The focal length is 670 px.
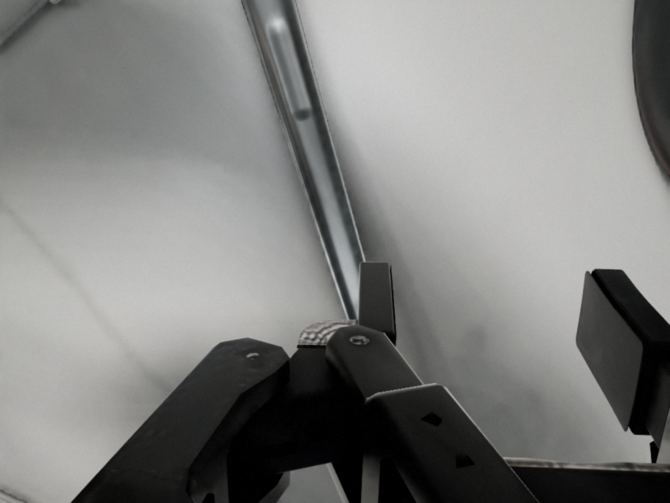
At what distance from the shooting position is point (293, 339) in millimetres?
287

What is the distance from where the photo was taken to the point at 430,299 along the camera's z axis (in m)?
0.291

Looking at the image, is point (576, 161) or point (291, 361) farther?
point (576, 161)

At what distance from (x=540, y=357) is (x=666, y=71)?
0.128 metres

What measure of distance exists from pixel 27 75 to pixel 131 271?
0.297 feet

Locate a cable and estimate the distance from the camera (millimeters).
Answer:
[14, 28], 272 millimeters

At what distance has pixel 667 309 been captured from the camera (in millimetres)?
299

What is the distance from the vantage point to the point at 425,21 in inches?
11.33

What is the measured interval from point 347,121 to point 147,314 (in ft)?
0.385

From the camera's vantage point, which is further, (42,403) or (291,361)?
(42,403)

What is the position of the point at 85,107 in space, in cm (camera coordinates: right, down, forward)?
(-10.3, -6.0, 27.8)

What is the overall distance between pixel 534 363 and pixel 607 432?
4.6 cm

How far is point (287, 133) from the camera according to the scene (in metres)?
0.273

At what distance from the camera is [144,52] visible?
279 millimetres

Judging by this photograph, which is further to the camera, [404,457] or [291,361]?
[291,361]

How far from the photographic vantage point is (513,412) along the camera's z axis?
29.5 centimetres

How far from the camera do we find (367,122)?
287 millimetres

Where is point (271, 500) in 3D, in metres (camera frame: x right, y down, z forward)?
(-0.011, 0.043, 0.117)

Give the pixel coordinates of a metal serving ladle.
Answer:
(327, 185)
